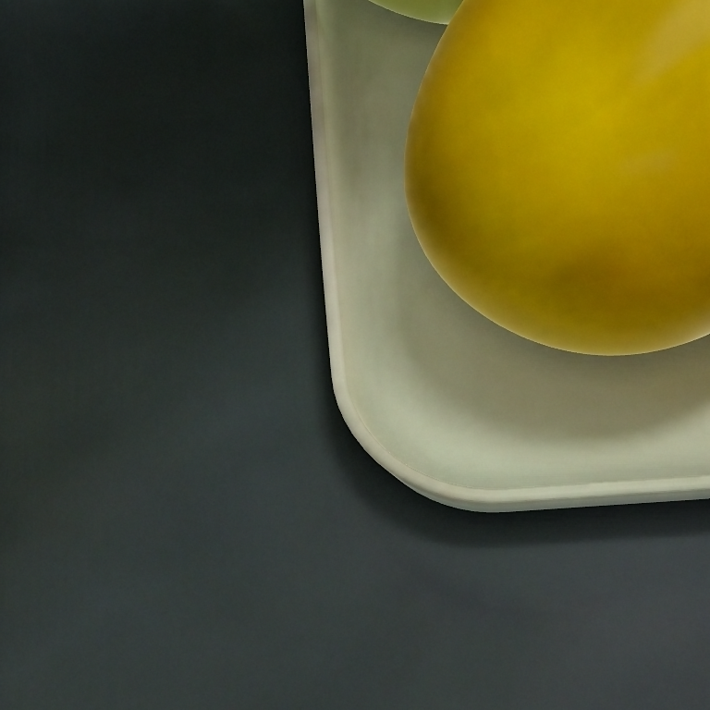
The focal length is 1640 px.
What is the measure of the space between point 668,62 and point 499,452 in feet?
0.279

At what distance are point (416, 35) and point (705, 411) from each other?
0.377 feet

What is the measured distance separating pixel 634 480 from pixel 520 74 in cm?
7.6

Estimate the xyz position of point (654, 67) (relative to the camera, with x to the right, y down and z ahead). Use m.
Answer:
(0.048, -0.046, 0.264)

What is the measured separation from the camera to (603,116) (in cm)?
26.4

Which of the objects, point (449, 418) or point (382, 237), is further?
point (382, 237)

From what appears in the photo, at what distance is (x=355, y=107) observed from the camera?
0.361 meters

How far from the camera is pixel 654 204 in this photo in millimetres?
266

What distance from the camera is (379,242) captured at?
34.1cm

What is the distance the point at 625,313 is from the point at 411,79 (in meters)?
0.106

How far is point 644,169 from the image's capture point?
26.4cm

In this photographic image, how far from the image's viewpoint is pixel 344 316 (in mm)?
320

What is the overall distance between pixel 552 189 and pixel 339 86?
0.105 metres

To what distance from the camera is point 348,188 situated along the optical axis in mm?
346

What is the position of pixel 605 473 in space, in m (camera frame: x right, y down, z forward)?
(0.047, 0.022, 0.309)

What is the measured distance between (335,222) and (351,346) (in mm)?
28

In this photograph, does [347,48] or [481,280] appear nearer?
[481,280]

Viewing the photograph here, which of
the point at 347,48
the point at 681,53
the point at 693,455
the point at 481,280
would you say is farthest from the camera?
the point at 347,48

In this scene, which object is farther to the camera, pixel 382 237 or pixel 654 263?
pixel 382 237

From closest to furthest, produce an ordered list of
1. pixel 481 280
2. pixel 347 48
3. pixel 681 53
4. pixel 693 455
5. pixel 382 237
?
pixel 681 53 → pixel 481 280 → pixel 693 455 → pixel 382 237 → pixel 347 48

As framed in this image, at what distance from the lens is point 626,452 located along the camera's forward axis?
311 mm

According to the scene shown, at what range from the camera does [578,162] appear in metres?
0.266

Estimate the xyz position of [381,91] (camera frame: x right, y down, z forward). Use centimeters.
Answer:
(0.6, -5.9, 36.4)
